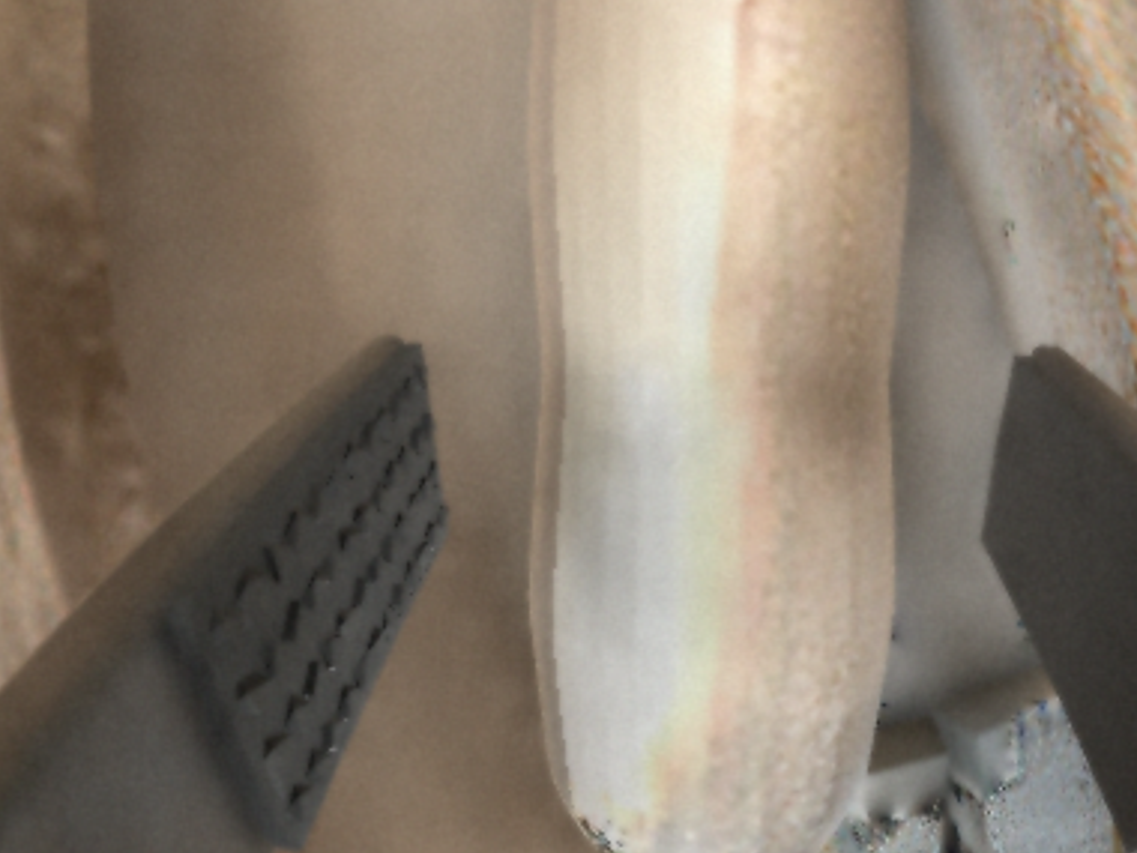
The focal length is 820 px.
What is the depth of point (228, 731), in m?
0.048
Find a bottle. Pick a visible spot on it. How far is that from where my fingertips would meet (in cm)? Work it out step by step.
Where the fingertips would meet: pixel (718, 442), depth ≈ 9.1 cm
Bottle: pixel (665, 627), depth ≈ 10.1 cm
Ahead = object depth − fingertip depth = 10.1 − 9.1 = 1.0 cm
Right of the fingertips ≈ -0.6 cm
Down from the fingertips ≈ 2.2 cm
Straight-line distance = √(ahead² + right² + down²) = √(1.0² + (-0.6)² + 2.2²) = 2.5 cm
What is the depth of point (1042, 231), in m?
0.106
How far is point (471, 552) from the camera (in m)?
0.162
